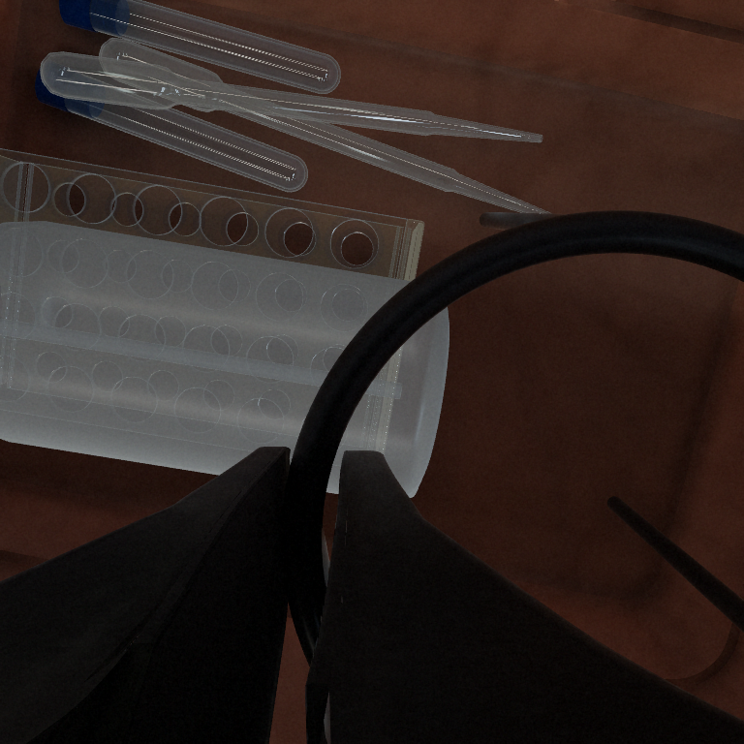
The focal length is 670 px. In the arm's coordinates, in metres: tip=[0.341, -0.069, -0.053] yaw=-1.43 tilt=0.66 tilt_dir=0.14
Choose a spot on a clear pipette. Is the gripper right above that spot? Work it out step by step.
Clear pipette: pixel (135, 79)
Going straight down, the gripper lands at: (334, 393)
Offset right in the picture ~ -0.060 m
Offset up in the picture ~ 0.080 m
Picture right, in the arm's axes = (cos(yaw), sin(yaw)) = (cos(-1.43), sin(-1.43)) = (0.140, -0.990)
Picture up, in the arm's axes = (-sin(yaw), cos(yaw)) = (0.990, 0.140)
Move = offset right * picture right + offset up * picture up = -0.060 * (0.140, -0.990) + 0.080 * (0.990, 0.140) = (0.071, 0.071) m
Target = tip + move = (0.341, -0.069) + (0.071, 0.071) = (0.412, 0.002) m
Length of the move = sqrt(0.071**2 + 0.071**2) = 0.100 m
Lined up (within 0.02 m)? 0.100 >= 0.02, so no
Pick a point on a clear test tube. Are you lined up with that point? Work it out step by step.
Clear test tube: pixel (316, 67)
Going straight down, the gripper lands at: (334, 393)
Offset right in the picture ~ -0.009 m
Offset up in the picture ~ 0.087 m
Picture right, in the arm's axes = (cos(yaw), sin(yaw)) = (cos(-1.43), sin(-1.43)) = (0.140, -0.990)
Picture up, in the arm's axes = (-sin(yaw), cos(yaw)) = (0.990, 0.140)
Move = offset right * picture right + offset up * picture up = -0.009 * (0.140, -0.990) + 0.087 * (0.990, 0.140) = (0.085, 0.021) m
Target = tip + move = (0.341, -0.069) + (0.085, 0.021) = (0.426, -0.048) m
Length of the move = sqrt(0.085**2 + 0.021**2) = 0.088 m
Lined up (within 0.02 m)? 0.088 >= 0.02, so no
